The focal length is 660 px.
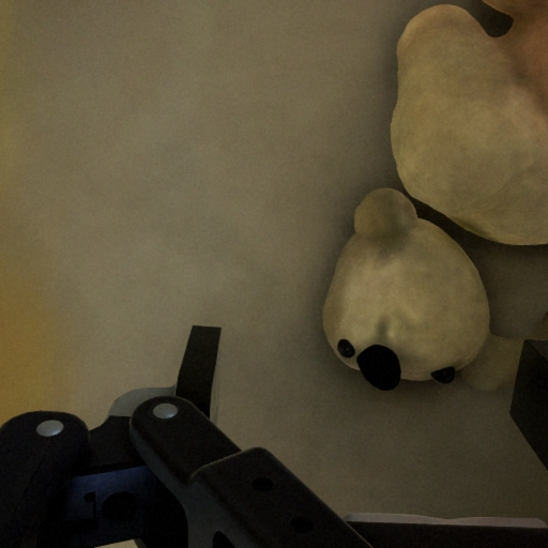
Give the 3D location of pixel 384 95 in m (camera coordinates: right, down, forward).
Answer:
(0.040, -0.064, 0.235)

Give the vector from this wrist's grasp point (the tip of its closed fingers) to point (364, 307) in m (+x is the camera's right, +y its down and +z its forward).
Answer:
(0.005, -0.010, 0.031)

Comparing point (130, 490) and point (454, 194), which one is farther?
point (454, 194)

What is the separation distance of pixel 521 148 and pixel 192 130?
117 millimetres

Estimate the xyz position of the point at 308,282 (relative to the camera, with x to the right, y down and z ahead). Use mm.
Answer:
(12, 3, 232)

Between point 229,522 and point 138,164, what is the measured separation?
17.6 cm

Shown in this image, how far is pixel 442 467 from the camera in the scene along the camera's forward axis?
0.718 feet

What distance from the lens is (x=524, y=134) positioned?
178mm

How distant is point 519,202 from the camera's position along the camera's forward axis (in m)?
0.189

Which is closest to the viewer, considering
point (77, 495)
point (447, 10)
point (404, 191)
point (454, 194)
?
point (77, 495)

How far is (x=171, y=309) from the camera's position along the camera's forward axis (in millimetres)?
235

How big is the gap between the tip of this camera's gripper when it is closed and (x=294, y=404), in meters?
0.064

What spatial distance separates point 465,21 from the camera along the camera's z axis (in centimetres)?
20.3

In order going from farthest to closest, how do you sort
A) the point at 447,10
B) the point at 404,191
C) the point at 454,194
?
the point at 404,191, the point at 447,10, the point at 454,194

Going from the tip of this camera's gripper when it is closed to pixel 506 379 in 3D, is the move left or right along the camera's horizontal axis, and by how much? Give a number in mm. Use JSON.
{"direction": "right", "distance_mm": 54}

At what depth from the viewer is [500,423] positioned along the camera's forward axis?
21.8 cm

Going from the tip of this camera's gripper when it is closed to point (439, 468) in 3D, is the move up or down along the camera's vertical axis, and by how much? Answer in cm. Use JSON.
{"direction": "down", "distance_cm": 4.4}

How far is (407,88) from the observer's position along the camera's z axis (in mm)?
197

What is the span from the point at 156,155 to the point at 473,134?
0.384 feet

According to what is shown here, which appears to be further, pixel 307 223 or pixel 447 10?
pixel 307 223

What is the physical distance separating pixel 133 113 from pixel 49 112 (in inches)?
1.24

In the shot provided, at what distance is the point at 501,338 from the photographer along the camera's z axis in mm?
221

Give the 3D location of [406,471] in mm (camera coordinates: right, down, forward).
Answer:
(44, 66, 220)

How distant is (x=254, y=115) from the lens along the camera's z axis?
23.9 cm

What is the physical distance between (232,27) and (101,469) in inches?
7.18

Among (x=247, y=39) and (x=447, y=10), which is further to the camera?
(x=247, y=39)

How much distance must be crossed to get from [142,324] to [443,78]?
13.0 centimetres
